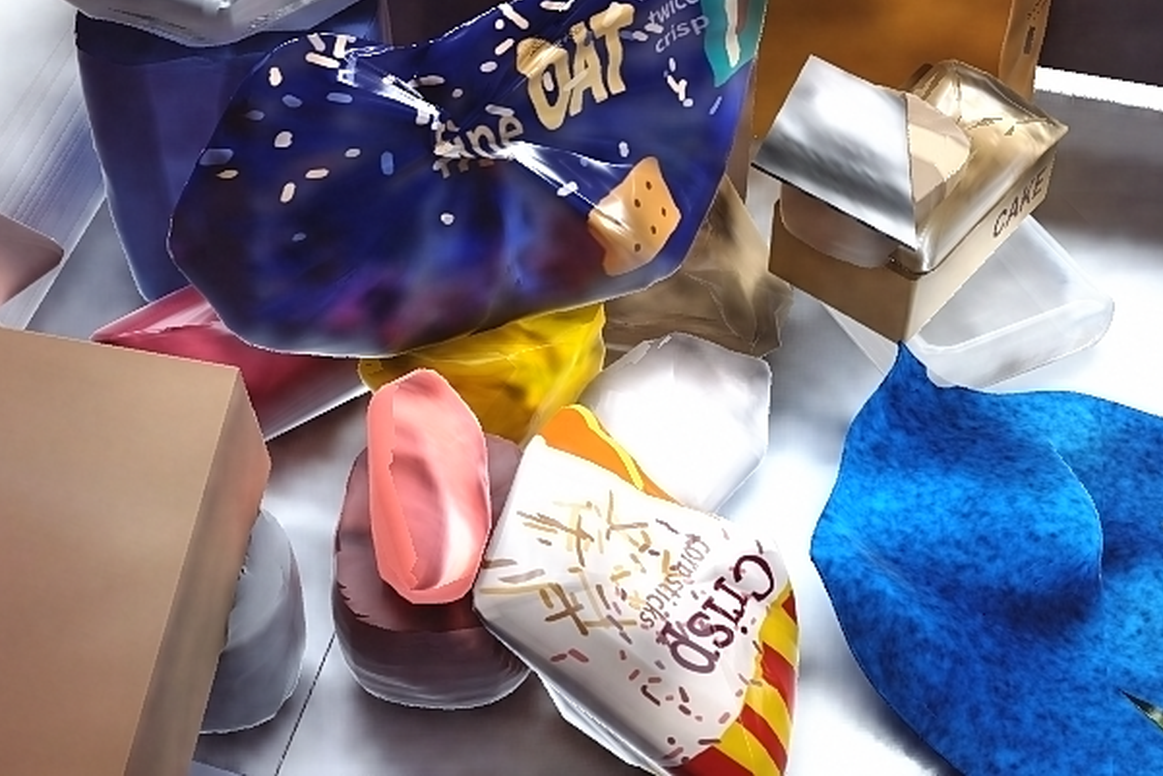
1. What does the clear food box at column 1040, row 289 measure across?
52 mm
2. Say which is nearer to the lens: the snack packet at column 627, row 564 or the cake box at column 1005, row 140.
The snack packet
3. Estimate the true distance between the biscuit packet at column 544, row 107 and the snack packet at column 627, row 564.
182 mm
